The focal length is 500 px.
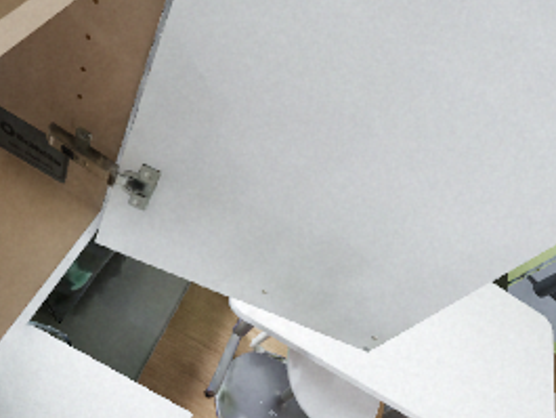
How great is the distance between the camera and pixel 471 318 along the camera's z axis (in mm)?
1898

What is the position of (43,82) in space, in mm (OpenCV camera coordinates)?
(-216, -109, 465)

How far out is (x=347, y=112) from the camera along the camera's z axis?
1.373 ft

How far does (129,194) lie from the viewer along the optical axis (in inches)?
20.30

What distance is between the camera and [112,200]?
52.9 cm

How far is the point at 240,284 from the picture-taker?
23.97 inches

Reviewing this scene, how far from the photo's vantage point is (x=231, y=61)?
399 mm

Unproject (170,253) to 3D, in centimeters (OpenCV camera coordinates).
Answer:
(-12.8, 5.7, 58.2)

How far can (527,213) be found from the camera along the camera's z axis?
469 millimetres

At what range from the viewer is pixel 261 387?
2078 millimetres

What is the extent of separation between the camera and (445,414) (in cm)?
157.3

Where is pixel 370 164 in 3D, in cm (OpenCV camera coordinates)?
(7.6, -3.1, 45.2)
